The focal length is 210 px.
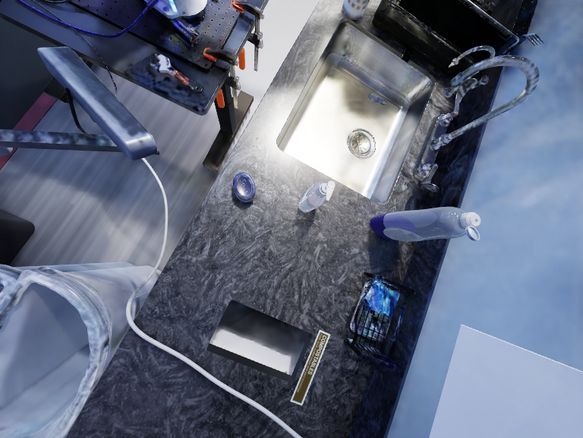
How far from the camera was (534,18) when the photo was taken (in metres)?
0.66

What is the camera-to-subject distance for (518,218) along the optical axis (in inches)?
17.20

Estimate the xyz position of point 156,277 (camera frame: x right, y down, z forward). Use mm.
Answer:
(-726, 313, 1122)

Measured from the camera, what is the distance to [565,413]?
7.9cm

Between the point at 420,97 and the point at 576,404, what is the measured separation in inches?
38.42

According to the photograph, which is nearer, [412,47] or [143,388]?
[143,388]

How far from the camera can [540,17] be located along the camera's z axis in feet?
2.09

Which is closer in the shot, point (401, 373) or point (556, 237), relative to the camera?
point (556, 237)

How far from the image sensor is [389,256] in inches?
24.49

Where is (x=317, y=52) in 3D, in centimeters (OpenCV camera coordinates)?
(8.1, -51.8, 64.7)

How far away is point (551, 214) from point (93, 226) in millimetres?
1818

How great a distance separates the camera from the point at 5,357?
0.58 metres

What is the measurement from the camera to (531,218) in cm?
41.7

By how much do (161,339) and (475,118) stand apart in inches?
42.74

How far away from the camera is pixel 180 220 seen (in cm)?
129.6

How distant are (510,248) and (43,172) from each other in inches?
79.76

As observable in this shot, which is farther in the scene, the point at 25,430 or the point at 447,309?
the point at 25,430
